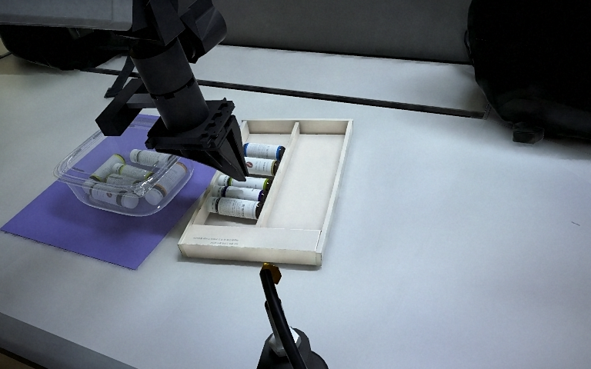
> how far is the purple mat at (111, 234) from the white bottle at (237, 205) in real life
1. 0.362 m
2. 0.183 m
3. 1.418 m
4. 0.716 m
2
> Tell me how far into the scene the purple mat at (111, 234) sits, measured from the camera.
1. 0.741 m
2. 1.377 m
1
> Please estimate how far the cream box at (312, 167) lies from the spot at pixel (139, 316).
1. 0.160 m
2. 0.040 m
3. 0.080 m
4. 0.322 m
4
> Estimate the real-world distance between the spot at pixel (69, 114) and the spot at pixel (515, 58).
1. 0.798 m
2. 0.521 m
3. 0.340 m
1
